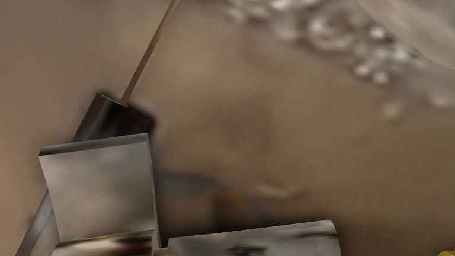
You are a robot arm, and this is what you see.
fingers to the spot at (441, 4) how far Answer: 0.065 metres
fingers to the spot at (213, 140) how far Answer: 0.028 metres
fingers to the spot at (78, 125) how far Answer: 0.042 metres
